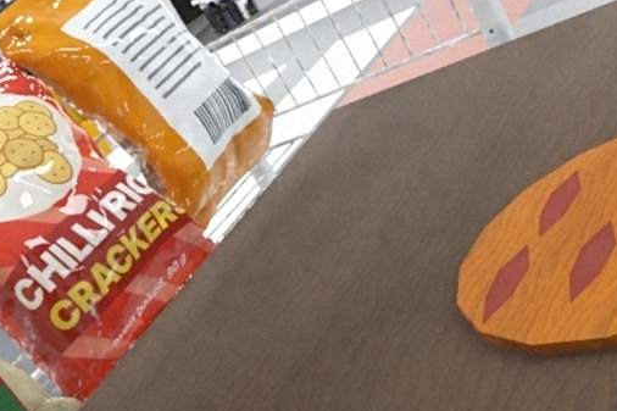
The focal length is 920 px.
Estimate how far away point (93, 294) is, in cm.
55.1
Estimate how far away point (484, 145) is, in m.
0.488
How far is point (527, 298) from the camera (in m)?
0.338
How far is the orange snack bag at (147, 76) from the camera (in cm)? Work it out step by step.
Real size ≈ 9.8 cm
Edges: (97, 126), (190, 34)
Size in the image = √((190 − 97)² + (126 − 34)²) = 131 px
Depth = focal length × real size / size in the image = 920 × 9.8 / 131 = 68.8 cm
